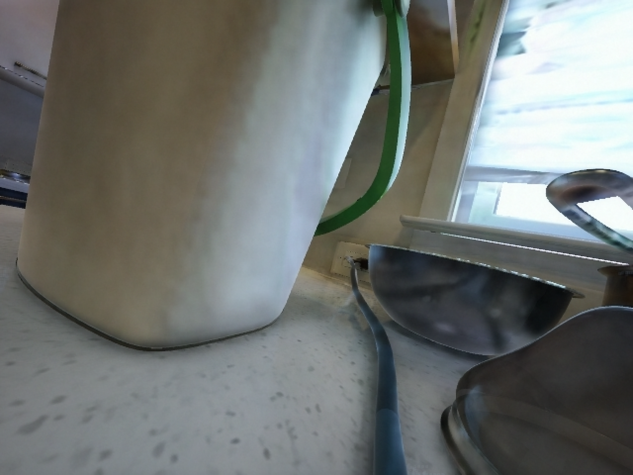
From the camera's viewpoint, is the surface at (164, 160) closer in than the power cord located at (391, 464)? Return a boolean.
false
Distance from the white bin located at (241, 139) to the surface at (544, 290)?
about 227mm
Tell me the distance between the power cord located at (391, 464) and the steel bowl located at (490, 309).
about 165mm
